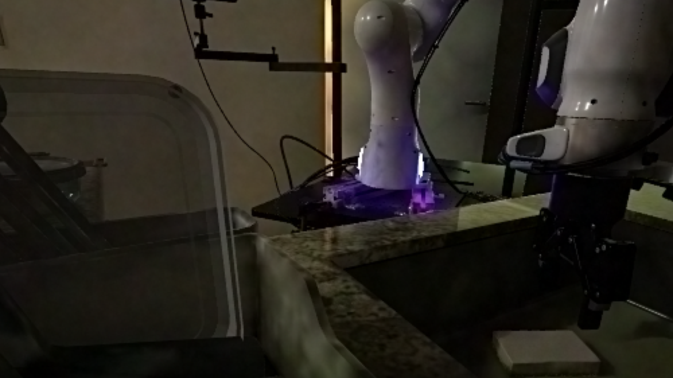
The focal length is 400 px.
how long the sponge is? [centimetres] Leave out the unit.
12.0

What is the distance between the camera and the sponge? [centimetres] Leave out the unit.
51.4

